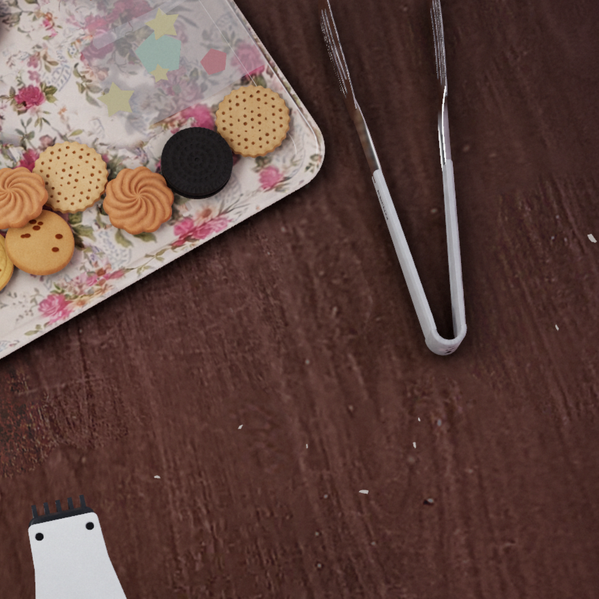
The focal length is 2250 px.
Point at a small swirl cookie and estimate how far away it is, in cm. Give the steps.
Location: (145, 196)
Edge pixels: (113, 226), (163, 176)
Span in the image = √((163 - 113)² + (226 - 176)²) = 71 px
Physical span ≈ 4.5 cm
Depth = focal length · physical span / span in the image = 2250 · 4.5 / 71 = 142.6 cm
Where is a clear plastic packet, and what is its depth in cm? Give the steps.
Location: (125, 70)
Edge pixels: (103, 90), (244, 22)
Span in the image = √((244 - 103)² + (90 - 22)²) = 157 px
Physical span ≈ 10.0 cm
Depth = focal length · physical span / span in the image = 2250 · 10.0 / 157 = 143.3 cm
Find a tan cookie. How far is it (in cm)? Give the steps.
Location: (258, 107)
Edge pixels: (231, 91), (275, 147)
Span in the image = √((275 - 231)² + (147 - 91)²) = 71 px
Physical span ≈ 4.6 cm
Depth = focal length · physical span / span in the image = 2250 · 4.6 / 71 = 145.8 cm
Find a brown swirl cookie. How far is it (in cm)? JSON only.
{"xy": [20, 188], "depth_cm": 138.6}
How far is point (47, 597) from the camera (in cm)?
112.2
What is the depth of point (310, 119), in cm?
142.1
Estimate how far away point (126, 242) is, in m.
1.40
